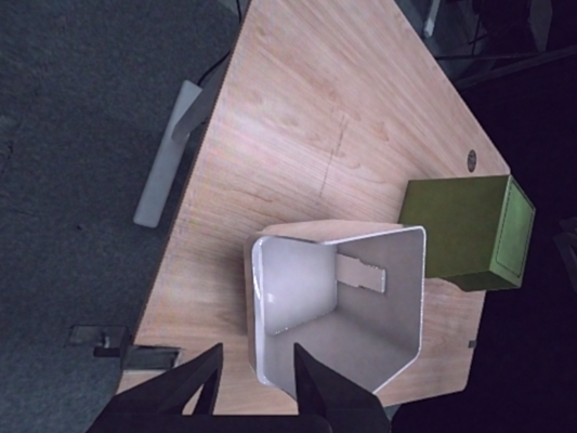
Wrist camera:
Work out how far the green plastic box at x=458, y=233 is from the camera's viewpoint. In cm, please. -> 34cm
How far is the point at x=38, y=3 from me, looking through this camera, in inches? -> 22in
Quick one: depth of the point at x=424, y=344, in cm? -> 50cm
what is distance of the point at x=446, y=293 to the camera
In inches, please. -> 21in
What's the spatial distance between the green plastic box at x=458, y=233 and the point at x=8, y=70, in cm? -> 98cm
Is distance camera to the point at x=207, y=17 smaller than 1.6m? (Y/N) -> Y
